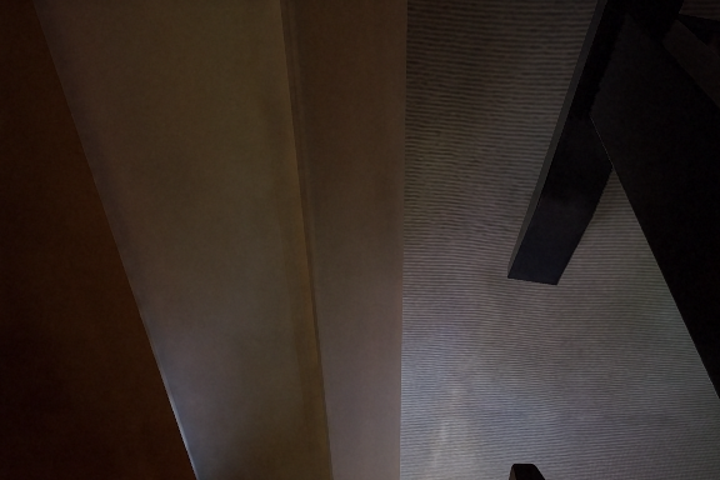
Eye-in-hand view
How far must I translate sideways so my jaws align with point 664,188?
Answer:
18.2 cm to the right.
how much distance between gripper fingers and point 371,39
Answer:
7.8 cm.
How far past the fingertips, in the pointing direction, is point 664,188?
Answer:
29.4 cm.
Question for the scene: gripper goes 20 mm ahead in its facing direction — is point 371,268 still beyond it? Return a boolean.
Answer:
True
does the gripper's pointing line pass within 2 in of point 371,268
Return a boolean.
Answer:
True
